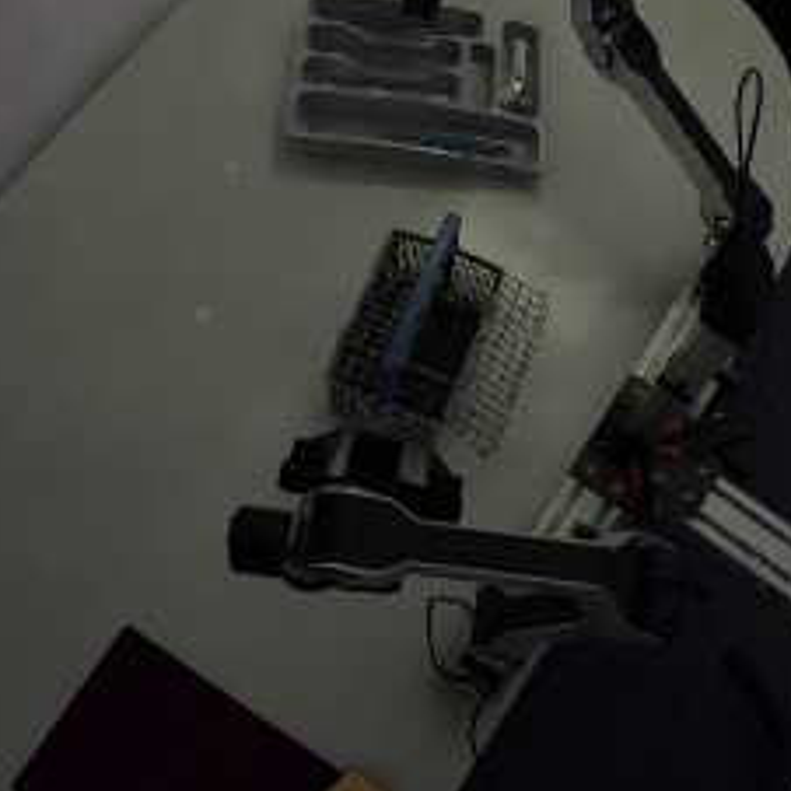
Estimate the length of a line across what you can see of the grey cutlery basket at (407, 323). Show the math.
True size ≈ 15.6 cm
Edge pixels: (360, 297), (478, 353)
Apparent size = √((478 − 360)² + (353 − 297)²) = 131 px
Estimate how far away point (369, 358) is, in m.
1.143
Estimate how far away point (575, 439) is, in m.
1.188
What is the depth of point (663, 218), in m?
1.265
